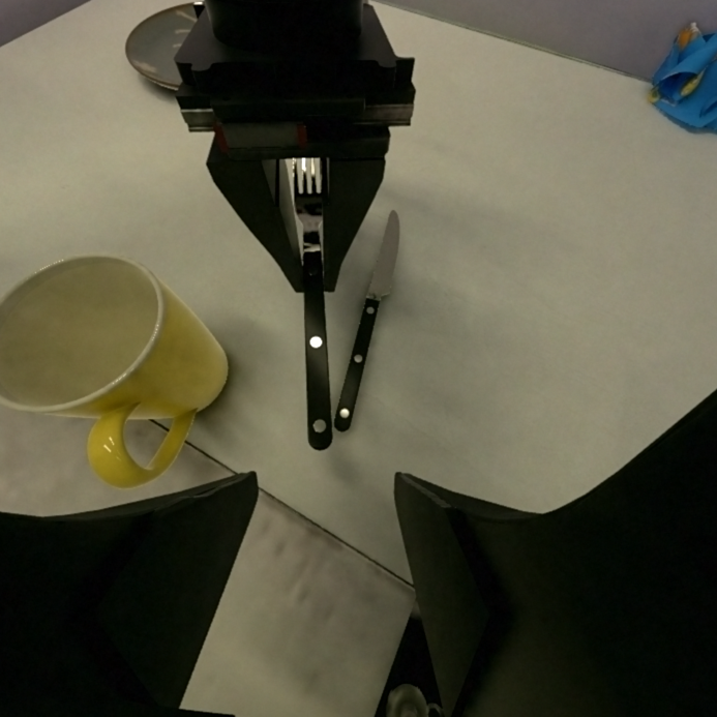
How far away does the fork at column 316, row 388 sit from the point where this was shot? Answer: Roughly 5.7 inches.
Ranking the knife at column 364, row 335 and the yellow mug at column 162, row 361 by distance from the camera, which comes out farther? Answer: Probably the knife.
Find the distance between pixel column 551, row 658 and the camera. Answer: Looks like 1.5 inches.
How much larger is the depth of pixel column 254, row 540 than that of pixel column 184, row 374? Answer: The gap is 1.3 inches.
At what distance from the camera does pixel column 30, row 72 appear? Answer: Roughly 12.1 inches from the viewpoint.
